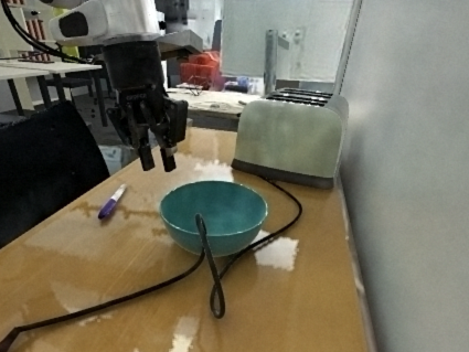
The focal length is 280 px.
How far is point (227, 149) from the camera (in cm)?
87.3
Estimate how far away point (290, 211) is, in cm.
57.1
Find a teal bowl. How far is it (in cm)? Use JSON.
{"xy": [223, 203], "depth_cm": 52.4}
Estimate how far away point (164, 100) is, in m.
0.387
